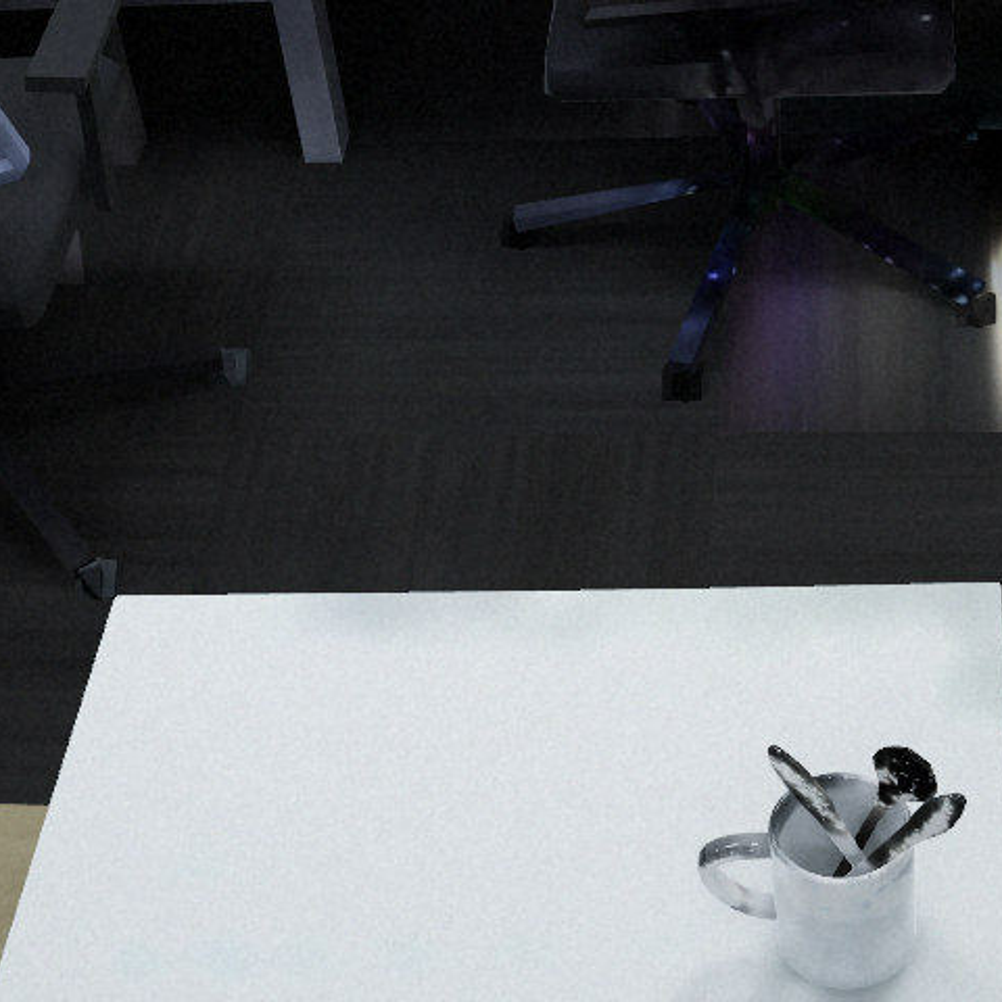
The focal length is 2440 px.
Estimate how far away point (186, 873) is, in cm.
132.9
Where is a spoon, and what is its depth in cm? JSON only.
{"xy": [909, 771], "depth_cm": 117.9}
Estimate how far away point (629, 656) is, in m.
1.41
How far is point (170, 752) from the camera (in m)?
1.40
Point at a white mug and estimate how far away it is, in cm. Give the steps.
Location: (852, 938)
Endpoints: (705, 845), (916, 936)
Span in the image = sqrt((916 - 705)^2 + (936 - 845)^2) = 230 px
Real span: about 11.8 cm
Distance from the camera = focal length * real span / span in the image = 2440 * 11.8 / 230 = 125.2 cm
